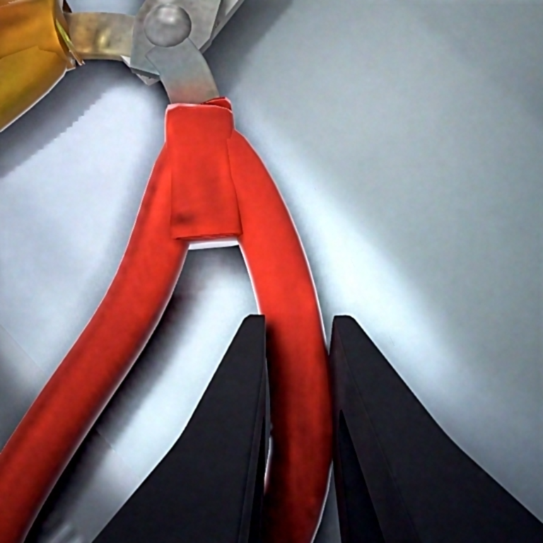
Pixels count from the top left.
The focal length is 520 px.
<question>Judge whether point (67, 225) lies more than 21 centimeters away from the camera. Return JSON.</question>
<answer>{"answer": false}</answer>
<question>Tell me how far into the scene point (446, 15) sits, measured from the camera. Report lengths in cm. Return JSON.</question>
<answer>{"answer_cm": 11.2}</answer>
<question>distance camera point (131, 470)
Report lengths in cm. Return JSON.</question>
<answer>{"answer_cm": 9.2}</answer>
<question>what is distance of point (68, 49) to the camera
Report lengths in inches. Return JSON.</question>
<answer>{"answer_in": 3.9}</answer>
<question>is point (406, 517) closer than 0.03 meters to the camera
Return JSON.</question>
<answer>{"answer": false}</answer>
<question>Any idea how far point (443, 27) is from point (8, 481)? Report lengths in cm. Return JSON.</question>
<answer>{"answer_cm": 12.0}</answer>
